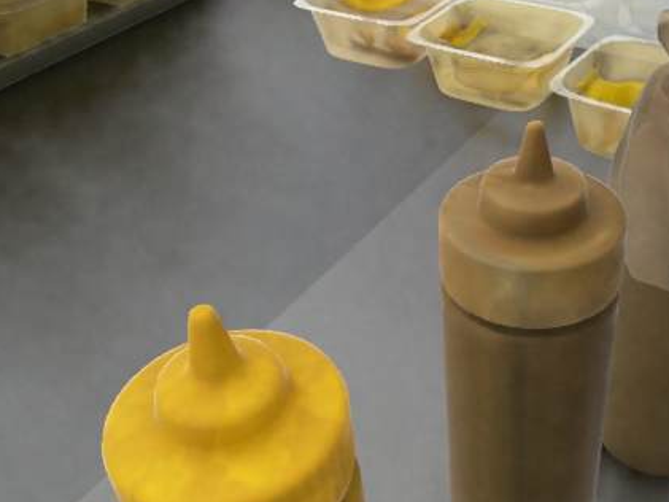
Seen from the camera, the surface at (186, 289) lies at a depth of five hundred twenty-nine millimetres.
For the surface at (305, 266) versus the surface at (40, 61), closer to the camera is the surface at (305, 266).
The picture puts the surface at (100, 235) at a depth of five hundred eighty-five millimetres.
As the crow flies, the surface at (305, 266) to the surface at (61, 272) is one hundred fifty-two millimetres.
The picture puts the surface at (38, 69) at a depth of eight hundred six millimetres.
